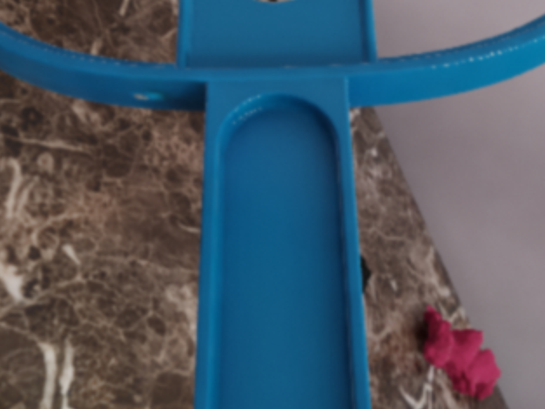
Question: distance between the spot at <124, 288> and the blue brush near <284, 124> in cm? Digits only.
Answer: 22.3

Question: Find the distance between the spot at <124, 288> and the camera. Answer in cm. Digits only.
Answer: 31.0

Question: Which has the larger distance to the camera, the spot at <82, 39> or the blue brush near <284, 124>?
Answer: spot at <82, 39>

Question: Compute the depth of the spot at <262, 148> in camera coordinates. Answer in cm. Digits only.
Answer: 9.8

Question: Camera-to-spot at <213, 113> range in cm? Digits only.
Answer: 9.7

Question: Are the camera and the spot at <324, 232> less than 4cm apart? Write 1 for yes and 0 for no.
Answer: 0

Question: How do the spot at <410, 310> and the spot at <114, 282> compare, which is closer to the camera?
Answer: spot at <114, 282>

